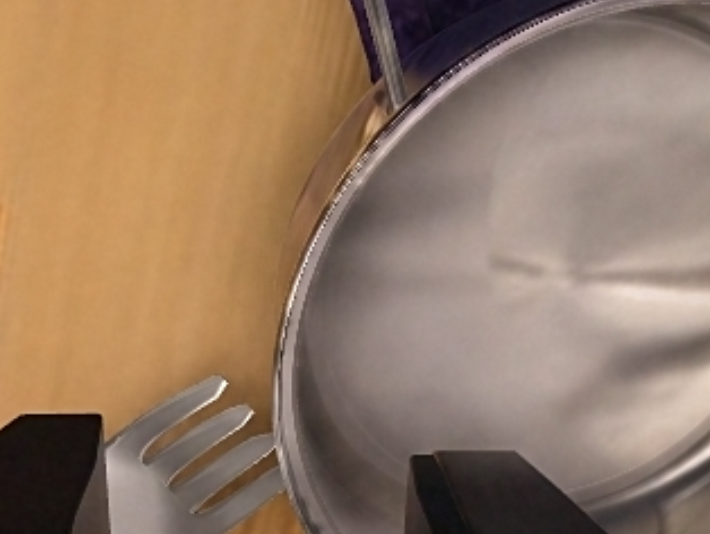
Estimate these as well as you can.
1. Next, the distance between the silver metal pot near (586, 186) and the spot at pixel (697, 209).
19 mm
2. Out of the fork near (170, 532) and the spot at pixel (435, 526), which is closer in?
the spot at pixel (435, 526)
3. Kindly provide the distance between the spot at pixel (634, 202) and the fork near (170, 532).
89 mm
4. How far away does the spot at pixel (218, 507) sit from the point where this was shot?
234 mm
5. What's the depth of the silver metal pot near (586, 186) in this frame?
223 mm
